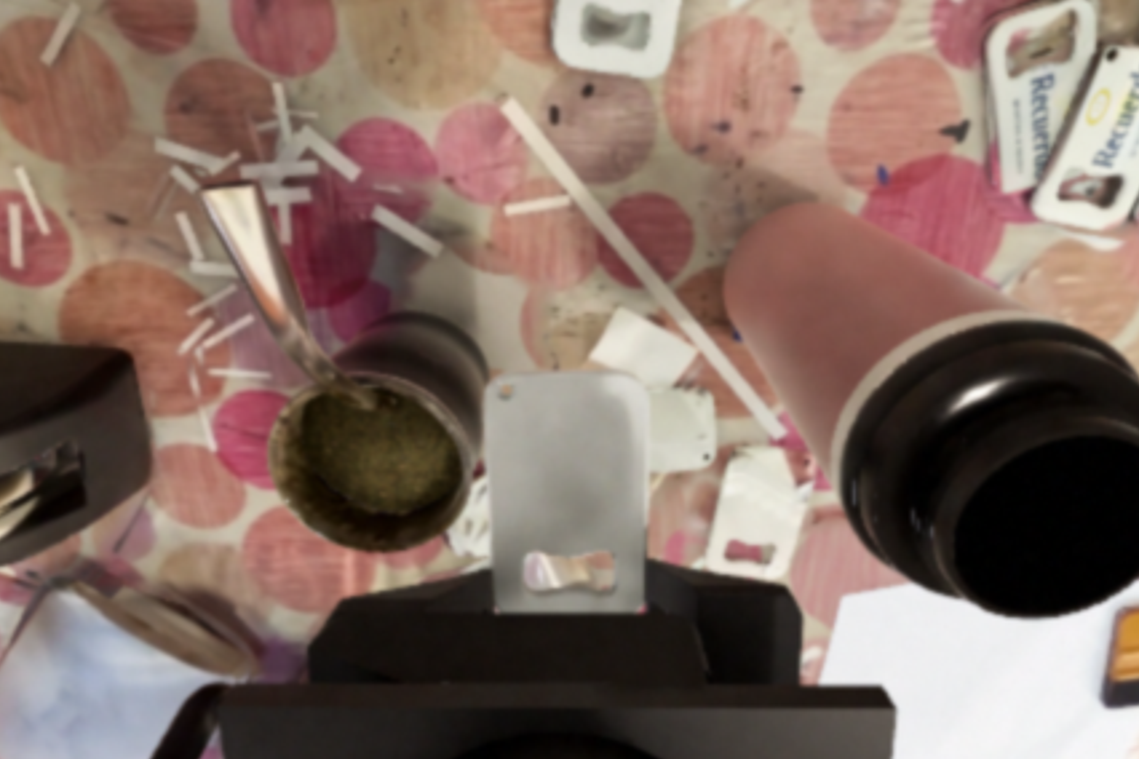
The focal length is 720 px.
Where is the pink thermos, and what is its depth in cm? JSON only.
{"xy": [870, 330], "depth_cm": 19.7}
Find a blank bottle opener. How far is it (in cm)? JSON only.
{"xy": [557, 477], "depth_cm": 20.0}
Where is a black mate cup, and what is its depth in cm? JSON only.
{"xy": [383, 356], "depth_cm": 28.1}
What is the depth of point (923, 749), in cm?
46.7
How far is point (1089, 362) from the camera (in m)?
0.160
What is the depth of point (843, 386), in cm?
19.4
